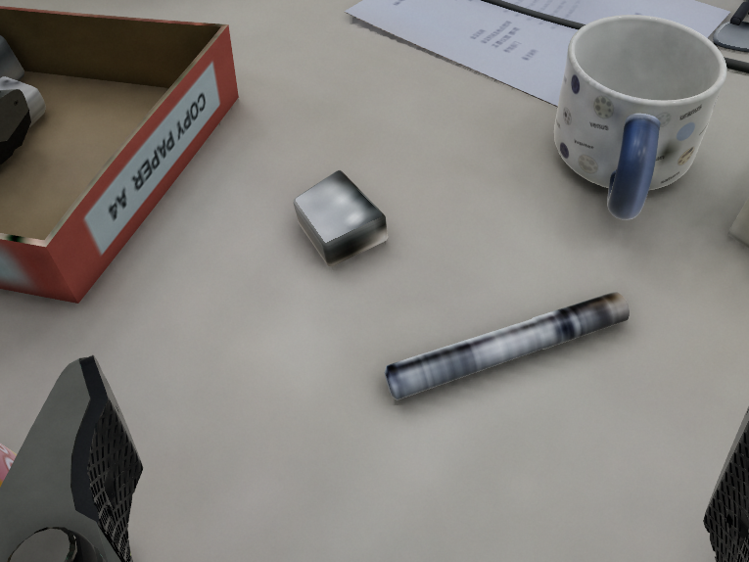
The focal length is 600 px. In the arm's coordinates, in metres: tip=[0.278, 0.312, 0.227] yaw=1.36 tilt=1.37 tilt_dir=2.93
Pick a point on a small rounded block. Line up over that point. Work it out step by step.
Small rounded block: pixel (344, 225)
Going straight down, the gripper lands at: (438, 551)
Gap right in the image: about -0.053 m
Gap up in the image: about 0.182 m
Image right, in the arm's axes = (cos(yaw), sin(yaw)) = (cos(1.36), sin(1.36)) = (0.209, 0.978)
Image up, in the arm's axes = (-sin(yaw), cos(yaw)) = (-0.978, 0.209)
Move = gap right * image right + gap up * image up = -0.053 * (0.209, 0.978) + 0.182 * (-0.978, 0.209) = (-0.189, -0.014) m
Goal = tip + move = (0.278, 0.312) + (-0.189, -0.014) = (0.089, 0.298) m
Distance to move = sqrt((-0.189)^2 + (-0.014)^2) = 0.190 m
Lined up to begin with (within 0.02 m)? 0.190 >= 0.02, so no
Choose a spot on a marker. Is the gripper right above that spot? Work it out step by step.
Marker: pixel (555, 328)
Going straight down, the gripper lands at: (438, 551)
Gap right in the image: about 0.068 m
Gap up in the image: about 0.106 m
Image right, in the arm's axes = (cos(yaw), sin(yaw)) = (cos(1.36), sin(1.36)) = (0.209, 0.978)
Image up, in the arm's axes = (-sin(yaw), cos(yaw)) = (-0.978, 0.209)
Move = gap right * image right + gap up * image up = 0.068 * (0.209, 0.978) + 0.106 * (-0.978, 0.209) = (-0.089, 0.089) m
Goal = tip + move = (0.278, 0.312) + (-0.089, 0.089) = (0.189, 0.401) m
Distance to move = sqrt((-0.089)^2 + 0.089^2) = 0.126 m
Lined up (within 0.02 m)? 0.126 >= 0.02, so no
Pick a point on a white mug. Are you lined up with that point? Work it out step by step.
White mug: pixel (606, 116)
Going straight down, the gripper lands at: (438, 551)
Gap right in the image: about 0.113 m
Gap up in the image: about 0.228 m
Image right, in the arm's axes = (cos(yaw), sin(yaw)) = (cos(1.36), sin(1.36)) = (0.209, 0.978)
Image up, in the arm's axes = (-sin(yaw), cos(yaw)) = (-0.978, 0.209)
Move = gap right * image right + gap up * image up = 0.113 * (0.209, 0.978) + 0.228 * (-0.978, 0.209) = (-0.199, 0.158) m
Goal = tip + move = (0.278, 0.312) + (-0.199, 0.158) = (0.079, 0.470) m
Distance to move = sqrt((-0.199)^2 + 0.158^2) = 0.254 m
Lined up (within 0.02 m)? 0.254 >= 0.02, so no
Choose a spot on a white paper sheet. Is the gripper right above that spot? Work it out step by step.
White paper sheet: pixel (533, 58)
Going straight down, the gripper lands at: (438, 551)
Gap right in the image: about 0.098 m
Gap up in the image: about 0.392 m
Image right, in the arm's axes = (cos(yaw), sin(yaw)) = (cos(1.36), sin(1.36)) = (0.209, 0.978)
Image up, in the arm's axes = (-sin(yaw), cos(yaw)) = (-0.978, 0.209)
Move = gap right * image right + gap up * image up = 0.098 * (0.209, 0.978) + 0.392 * (-0.978, 0.209) = (-0.363, 0.178) m
Goal = tip + move = (0.278, 0.312) + (-0.363, 0.178) = (-0.085, 0.490) m
Distance to move = sqrt((-0.363)^2 + 0.178^2) = 0.404 m
Lined up (within 0.02 m)? 0.404 >= 0.02, so no
